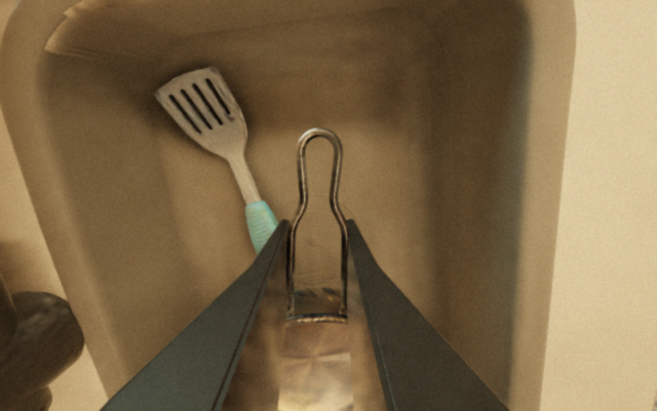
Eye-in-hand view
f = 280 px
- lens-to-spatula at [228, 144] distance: 15.7 cm
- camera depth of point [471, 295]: 13.3 cm
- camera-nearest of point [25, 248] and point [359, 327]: point [359, 327]
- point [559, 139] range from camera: 8.5 cm
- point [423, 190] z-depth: 16.1 cm
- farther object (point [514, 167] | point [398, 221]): point [398, 221]
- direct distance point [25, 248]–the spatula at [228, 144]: 9.4 cm
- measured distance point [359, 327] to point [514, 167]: 7.2 cm
